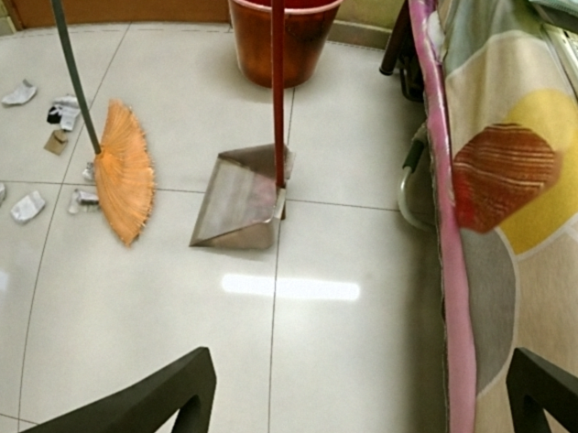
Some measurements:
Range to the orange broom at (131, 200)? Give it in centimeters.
97.4 centimeters.
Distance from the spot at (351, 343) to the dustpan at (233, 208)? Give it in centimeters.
Close to 42.3 centimeters.
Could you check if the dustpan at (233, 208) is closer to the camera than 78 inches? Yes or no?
yes
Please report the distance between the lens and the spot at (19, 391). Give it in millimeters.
The depth is 771 millimeters.
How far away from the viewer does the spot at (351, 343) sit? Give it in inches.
The depth is 34.6 inches.
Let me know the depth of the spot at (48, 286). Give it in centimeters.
I'd estimate 88.2 centimeters.
